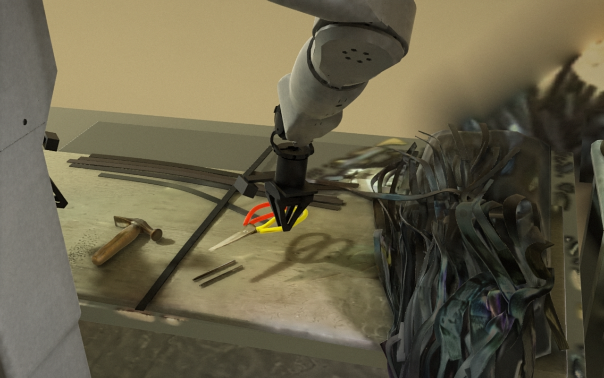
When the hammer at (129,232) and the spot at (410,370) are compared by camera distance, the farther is the hammer at (129,232).
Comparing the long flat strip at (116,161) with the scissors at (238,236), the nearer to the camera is the scissors.
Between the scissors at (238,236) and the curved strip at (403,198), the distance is 0.4m.
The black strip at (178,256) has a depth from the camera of 1.4m.
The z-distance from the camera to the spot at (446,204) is 1.4m.
